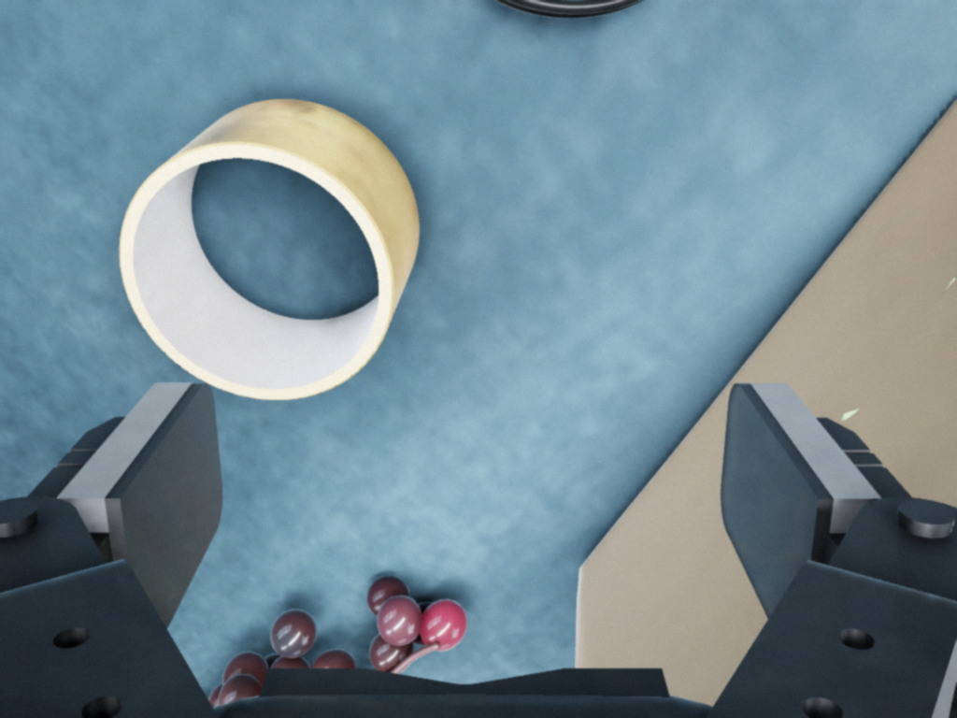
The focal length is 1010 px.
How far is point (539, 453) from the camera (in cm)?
39.4
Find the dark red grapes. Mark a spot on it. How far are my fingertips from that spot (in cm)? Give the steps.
Where the fingertips would meet: at (471, 443), depth ≈ 14.4 cm
Dark red grapes: at (407, 624), depth ≈ 40.6 cm
Ahead = object depth - fingertip depth = 40.6 - 14.4 = 26.2 cm
Right of the fingertips ≈ -2.8 cm
Down from the fingertips ≈ 9.4 cm
Total distance = sqrt(ahead^2 + right^2 + down^2) = sqrt(26.2^2 + (-2.8)^2 + 9.4^2) = 28.0 cm
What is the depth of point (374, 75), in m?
0.331
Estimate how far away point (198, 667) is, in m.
0.469
